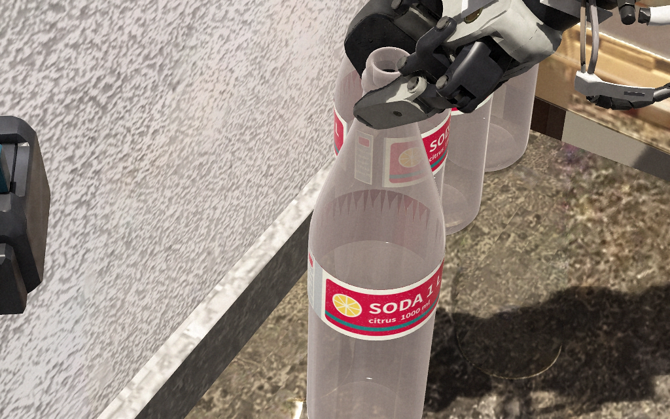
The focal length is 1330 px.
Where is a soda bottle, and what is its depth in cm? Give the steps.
Pixel: (354, 287)
Edge pixels: (307, 267), (442, 269)
Apparent size = sqrt((442 - 307)^2 + (269 - 267)^2) = 135 px
Actual size: about 8.2 cm
Depth = focal length * actual size / apparent size = 1330 * 8.2 / 135 = 80.8 cm
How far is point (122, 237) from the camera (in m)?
0.836
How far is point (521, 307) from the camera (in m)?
1.050
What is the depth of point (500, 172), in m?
1.159
